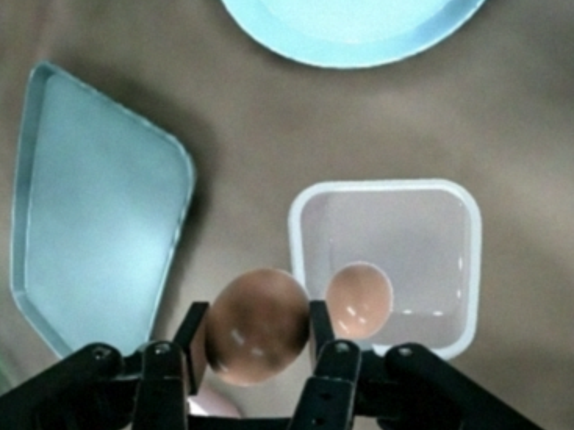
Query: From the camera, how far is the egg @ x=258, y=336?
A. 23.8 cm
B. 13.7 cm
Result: B. 13.7 cm
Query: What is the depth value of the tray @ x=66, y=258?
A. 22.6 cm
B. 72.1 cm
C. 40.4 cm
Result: C. 40.4 cm
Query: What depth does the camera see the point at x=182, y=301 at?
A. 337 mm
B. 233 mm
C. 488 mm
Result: A. 337 mm
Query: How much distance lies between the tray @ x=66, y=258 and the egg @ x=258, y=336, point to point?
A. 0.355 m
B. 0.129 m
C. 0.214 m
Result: A. 0.355 m
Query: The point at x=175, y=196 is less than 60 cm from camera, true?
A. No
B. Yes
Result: B. Yes
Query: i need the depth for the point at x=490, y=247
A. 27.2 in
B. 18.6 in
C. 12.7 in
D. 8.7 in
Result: D. 8.7 in
